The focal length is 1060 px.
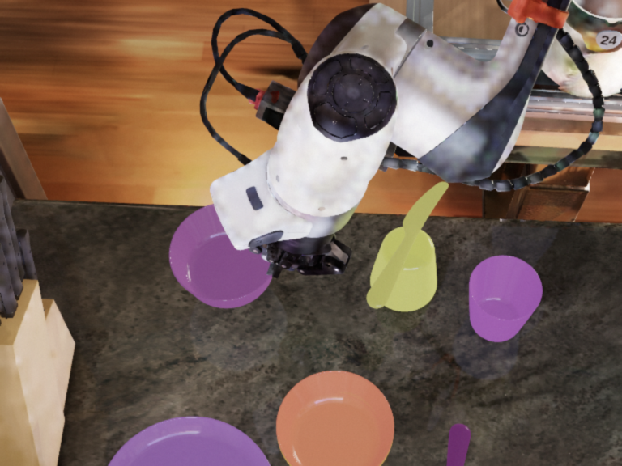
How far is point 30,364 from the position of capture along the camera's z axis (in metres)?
0.996

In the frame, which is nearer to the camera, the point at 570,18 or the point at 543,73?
the point at 570,18

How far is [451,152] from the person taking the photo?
2.826 feet

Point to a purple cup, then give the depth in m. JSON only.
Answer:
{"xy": [498, 289], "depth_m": 1.180}

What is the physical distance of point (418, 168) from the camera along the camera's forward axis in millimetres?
951

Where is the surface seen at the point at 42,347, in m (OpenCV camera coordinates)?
(-0.263, 0.112, 1.034)

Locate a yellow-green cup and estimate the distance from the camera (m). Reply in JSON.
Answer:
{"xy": [422, 274], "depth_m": 1.135}

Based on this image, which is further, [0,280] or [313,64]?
[0,280]

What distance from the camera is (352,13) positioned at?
876 mm

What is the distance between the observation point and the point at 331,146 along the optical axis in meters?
0.795

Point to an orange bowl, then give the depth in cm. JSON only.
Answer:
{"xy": [345, 435], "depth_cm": 111.1}

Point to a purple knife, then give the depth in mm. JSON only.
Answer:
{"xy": [456, 442], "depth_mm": 1109}

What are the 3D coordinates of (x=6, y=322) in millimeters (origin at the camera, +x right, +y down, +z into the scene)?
(-278, 82, 964)

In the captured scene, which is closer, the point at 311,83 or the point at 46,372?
the point at 311,83

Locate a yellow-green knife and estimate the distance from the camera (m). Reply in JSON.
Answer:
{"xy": [420, 216], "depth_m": 1.148}

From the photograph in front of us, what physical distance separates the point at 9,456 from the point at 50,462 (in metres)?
0.056

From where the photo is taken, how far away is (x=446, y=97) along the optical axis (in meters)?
0.852

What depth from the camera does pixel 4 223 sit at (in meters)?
0.935

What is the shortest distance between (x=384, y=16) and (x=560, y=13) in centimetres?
14.2

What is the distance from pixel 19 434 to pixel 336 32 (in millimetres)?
490

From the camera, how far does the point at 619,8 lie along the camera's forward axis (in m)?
1.284

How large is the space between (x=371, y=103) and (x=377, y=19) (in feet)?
0.348
